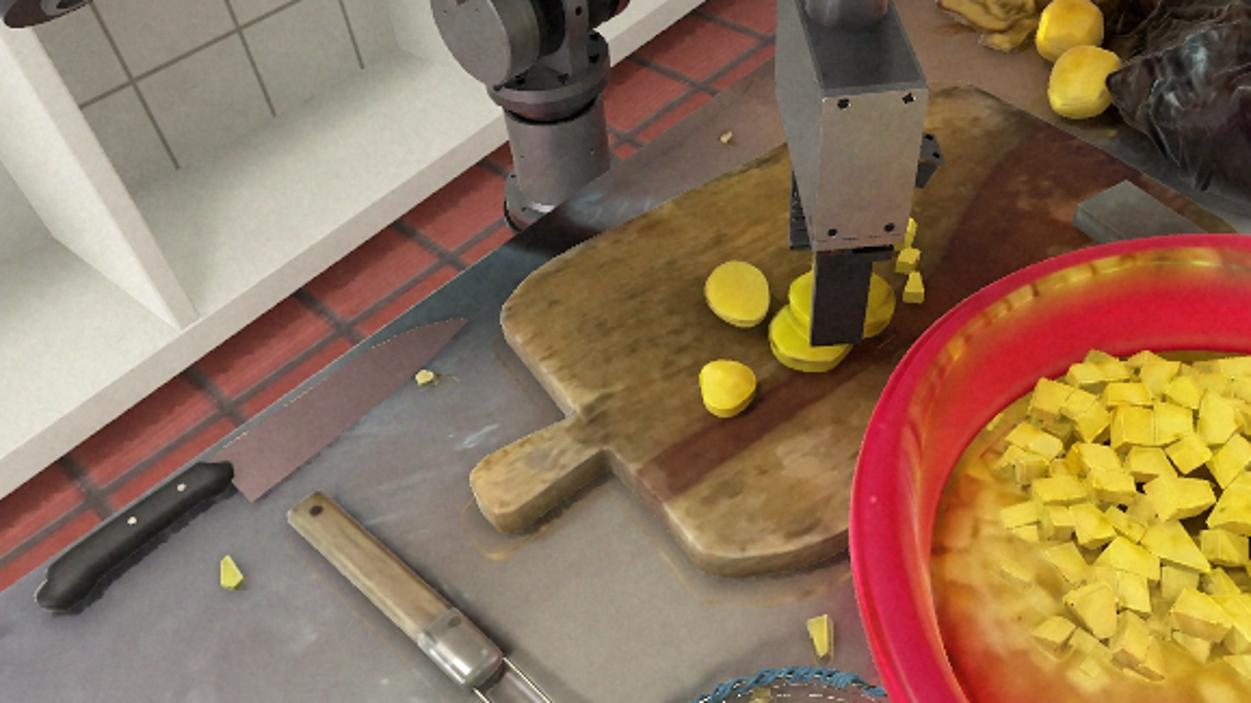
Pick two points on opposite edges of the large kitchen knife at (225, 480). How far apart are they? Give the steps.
Real span ≈ 30.4 cm
Edge pixels: (37, 603), (460, 328)
Apparent span = √((460 - 37)² + (603 - 328)²) = 505 px
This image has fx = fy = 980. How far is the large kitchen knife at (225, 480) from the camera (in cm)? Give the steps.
Depth = focal length × real span / apparent span = 980 × 30.4 / 505 = 59.0 cm
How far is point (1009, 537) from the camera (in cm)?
48.1
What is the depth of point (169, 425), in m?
1.863
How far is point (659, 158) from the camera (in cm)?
81.3
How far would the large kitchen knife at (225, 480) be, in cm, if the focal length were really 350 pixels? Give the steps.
Depth = focal length × real span / apparent span = 350 × 30.4 / 505 = 21.1 cm
